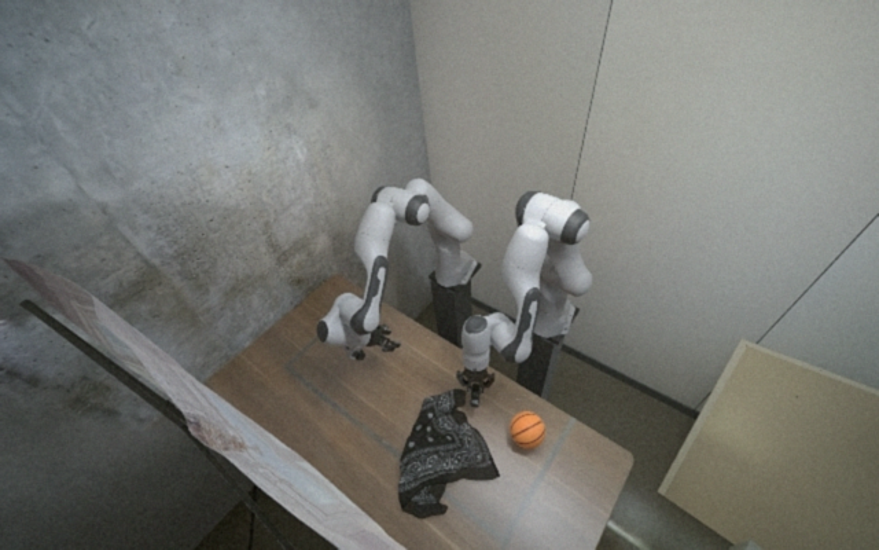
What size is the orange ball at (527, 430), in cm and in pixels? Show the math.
True size ≈ 11.2 cm
Opposite edges: (527, 411), (527, 447)
Size in pixels = 447 − 411 = 36 px
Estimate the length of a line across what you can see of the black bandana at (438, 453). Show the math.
True size ≈ 29.8 cm
Opposite edges: (399, 470), (481, 436)
Size in pixels = √((481 − 399)² + (470 − 436)²) = 89 px
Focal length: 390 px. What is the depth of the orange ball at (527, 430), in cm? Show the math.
Depth = focal length × true size ÷ size in pixels = 390 × 11.2 ÷ 36 = 121.3 cm
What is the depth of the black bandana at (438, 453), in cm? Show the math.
Depth = focal length × true size ÷ size in pixels = 390 × 29.8 ÷ 89 = 130.6 cm
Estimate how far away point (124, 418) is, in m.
1.40
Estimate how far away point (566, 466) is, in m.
1.28
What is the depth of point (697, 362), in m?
1.94
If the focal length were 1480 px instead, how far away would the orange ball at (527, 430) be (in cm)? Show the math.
Depth = focal length × true size ÷ size in pixels = 1480 × 11.2 ÷ 36 = 460.4 cm
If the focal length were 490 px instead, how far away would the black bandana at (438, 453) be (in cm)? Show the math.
Depth = focal length × true size ÷ size in pixels = 490 × 29.8 ÷ 89 = 164.1 cm
